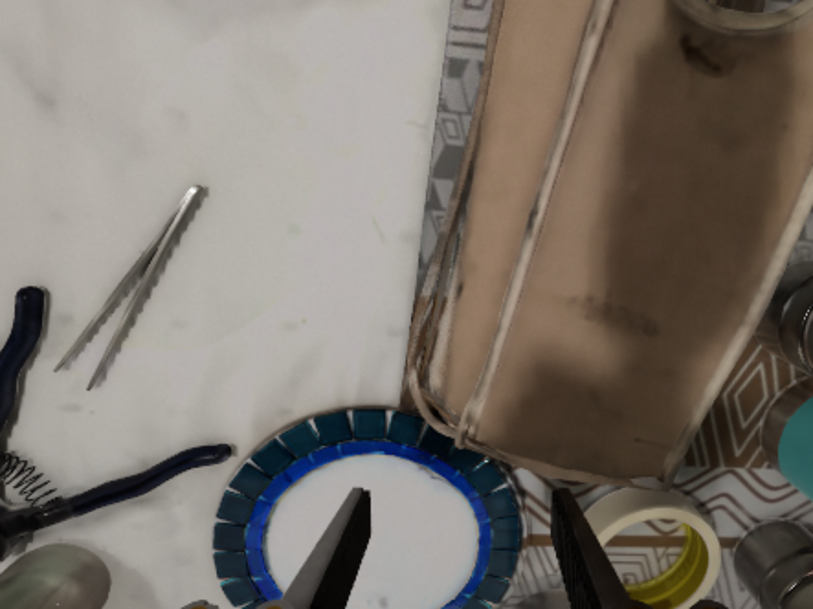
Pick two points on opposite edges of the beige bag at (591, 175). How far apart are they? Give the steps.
Actual size: about 14.9 cm
Edges: (464, 145), (802, 227)
Apparent size = sqrt((802 - 464)^2 + (227 - 145)^2) = 348 px
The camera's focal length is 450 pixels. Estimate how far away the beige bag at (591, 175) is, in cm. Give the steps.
Distance = focal length * actual size / apparent size = 450 * 14.9 / 348 = 19.3 cm
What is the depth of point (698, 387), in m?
0.214
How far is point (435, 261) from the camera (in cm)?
20.4
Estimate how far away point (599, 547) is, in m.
0.149
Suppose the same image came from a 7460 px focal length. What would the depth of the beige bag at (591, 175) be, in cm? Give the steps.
Distance = focal length * actual size / apparent size = 7460 * 14.9 / 348 = 319.4 cm
